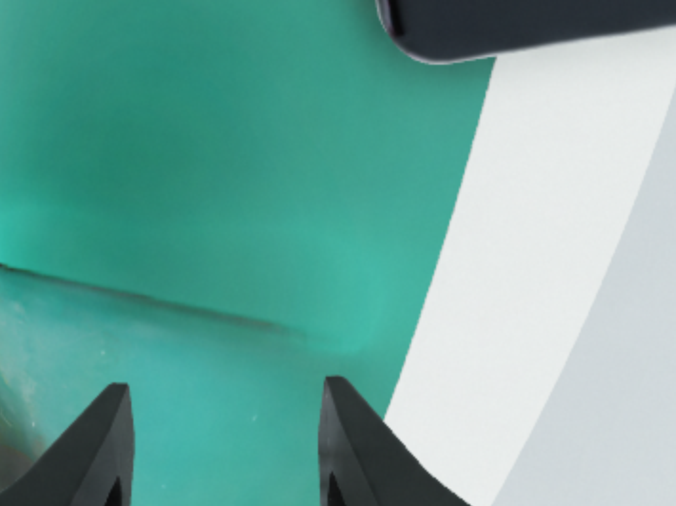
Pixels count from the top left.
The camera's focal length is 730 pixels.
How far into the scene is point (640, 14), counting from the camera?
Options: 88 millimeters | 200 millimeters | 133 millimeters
133 millimeters
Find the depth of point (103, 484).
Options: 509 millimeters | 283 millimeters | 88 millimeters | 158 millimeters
88 millimeters
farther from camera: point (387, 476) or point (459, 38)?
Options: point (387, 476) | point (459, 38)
point (459, 38)
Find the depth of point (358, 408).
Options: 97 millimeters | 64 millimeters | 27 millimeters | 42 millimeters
97 millimeters
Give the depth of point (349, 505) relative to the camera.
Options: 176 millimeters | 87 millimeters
87 millimeters
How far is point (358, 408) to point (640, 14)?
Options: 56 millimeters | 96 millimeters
96 millimeters
